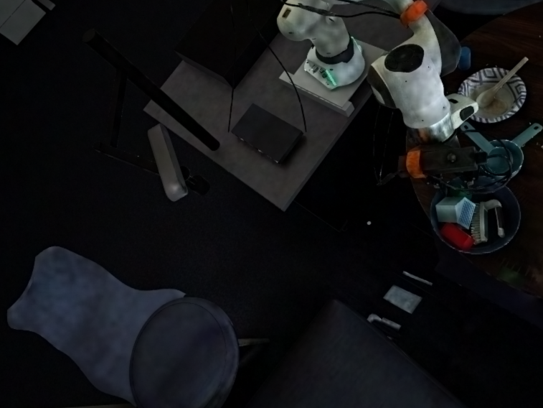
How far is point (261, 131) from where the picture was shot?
5.137 feet

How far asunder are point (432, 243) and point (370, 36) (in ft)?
3.298

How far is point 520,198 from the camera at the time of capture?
0.955 metres

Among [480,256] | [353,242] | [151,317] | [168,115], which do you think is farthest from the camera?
[353,242]

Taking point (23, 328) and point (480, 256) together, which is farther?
point (23, 328)

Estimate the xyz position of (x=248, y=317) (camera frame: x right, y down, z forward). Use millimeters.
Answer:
(-117, 576, 2299)

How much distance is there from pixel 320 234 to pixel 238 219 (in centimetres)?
51.0

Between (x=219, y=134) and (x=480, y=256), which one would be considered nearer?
(x=480, y=256)

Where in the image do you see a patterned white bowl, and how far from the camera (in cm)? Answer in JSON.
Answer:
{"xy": [510, 88], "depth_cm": 103.2}

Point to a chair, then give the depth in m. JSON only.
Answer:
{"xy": [161, 358], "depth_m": 1.903}

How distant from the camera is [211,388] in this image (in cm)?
176.4

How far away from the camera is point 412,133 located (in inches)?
32.44

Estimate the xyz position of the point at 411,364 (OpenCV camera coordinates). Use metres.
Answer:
(0.502, 0.572, 1.598)

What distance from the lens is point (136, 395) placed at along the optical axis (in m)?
1.894

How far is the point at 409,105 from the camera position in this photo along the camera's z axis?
0.763 meters

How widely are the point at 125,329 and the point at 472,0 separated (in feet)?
7.006

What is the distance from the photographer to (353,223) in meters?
2.236

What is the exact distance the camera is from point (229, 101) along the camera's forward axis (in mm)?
1736

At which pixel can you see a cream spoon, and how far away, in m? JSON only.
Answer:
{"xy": [480, 99], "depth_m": 1.053}

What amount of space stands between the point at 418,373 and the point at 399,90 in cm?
117.8

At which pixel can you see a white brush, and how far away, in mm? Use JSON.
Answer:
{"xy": [479, 215], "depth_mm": 954}
